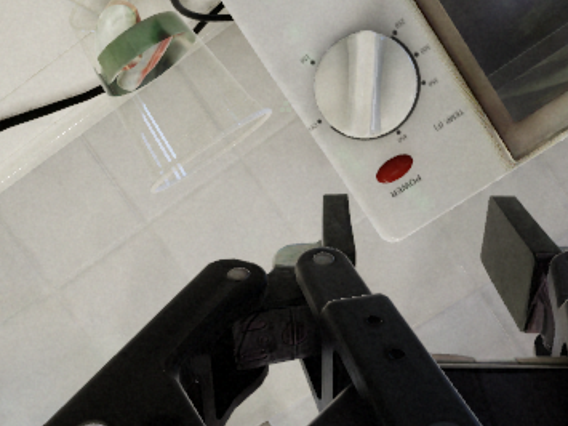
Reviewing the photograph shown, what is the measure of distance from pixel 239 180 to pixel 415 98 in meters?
0.313

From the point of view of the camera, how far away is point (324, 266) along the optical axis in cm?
12.1

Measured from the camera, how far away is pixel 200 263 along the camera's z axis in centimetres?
55.0

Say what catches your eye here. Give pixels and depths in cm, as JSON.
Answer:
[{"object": "clear plastic cup", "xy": [168, 68], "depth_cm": 33.1}]

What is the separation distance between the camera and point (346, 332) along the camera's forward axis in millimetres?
93

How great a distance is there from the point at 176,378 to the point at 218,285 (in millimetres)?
28

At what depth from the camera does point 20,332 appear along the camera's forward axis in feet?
1.873

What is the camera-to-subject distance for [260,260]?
54.5 centimetres

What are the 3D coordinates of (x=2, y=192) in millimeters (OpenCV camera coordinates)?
(-264, -18, 556)

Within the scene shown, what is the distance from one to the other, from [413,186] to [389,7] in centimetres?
7.4

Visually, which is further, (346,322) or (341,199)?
(341,199)

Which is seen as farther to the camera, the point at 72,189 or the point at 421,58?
the point at 72,189

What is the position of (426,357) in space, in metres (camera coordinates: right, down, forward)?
(0.021, 0.022, 0.086)

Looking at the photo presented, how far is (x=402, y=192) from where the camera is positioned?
250 mm

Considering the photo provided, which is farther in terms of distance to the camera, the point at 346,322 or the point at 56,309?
the point at 56,309

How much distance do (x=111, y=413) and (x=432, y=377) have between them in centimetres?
4.6

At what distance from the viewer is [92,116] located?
0.539 m

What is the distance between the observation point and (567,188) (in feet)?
1.698
